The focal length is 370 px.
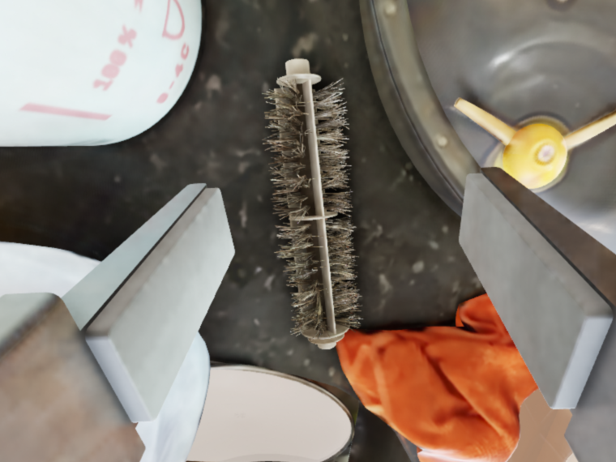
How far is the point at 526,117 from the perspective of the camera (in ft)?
0.50

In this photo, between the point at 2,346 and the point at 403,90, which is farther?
the point at 403,90

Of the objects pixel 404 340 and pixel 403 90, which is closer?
pixel 403 90

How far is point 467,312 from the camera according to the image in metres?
0.24

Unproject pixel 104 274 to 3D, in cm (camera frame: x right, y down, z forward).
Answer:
(-2.9, 0.7, 5.7)

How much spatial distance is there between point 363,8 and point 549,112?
0.10 m

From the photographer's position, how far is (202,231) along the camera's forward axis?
0.08m

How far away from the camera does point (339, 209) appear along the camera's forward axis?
0.723 feet

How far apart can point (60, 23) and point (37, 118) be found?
0.05m

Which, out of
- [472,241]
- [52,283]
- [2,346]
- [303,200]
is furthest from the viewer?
[303,200]

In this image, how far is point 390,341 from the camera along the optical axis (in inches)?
9.47

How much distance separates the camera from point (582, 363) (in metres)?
0.04

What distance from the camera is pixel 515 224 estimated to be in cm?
5.8

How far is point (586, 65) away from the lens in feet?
0.48

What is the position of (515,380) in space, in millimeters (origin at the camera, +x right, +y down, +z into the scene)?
(132, 96, 221)

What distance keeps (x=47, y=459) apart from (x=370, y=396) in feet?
0.77

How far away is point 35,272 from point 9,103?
72 millimetres
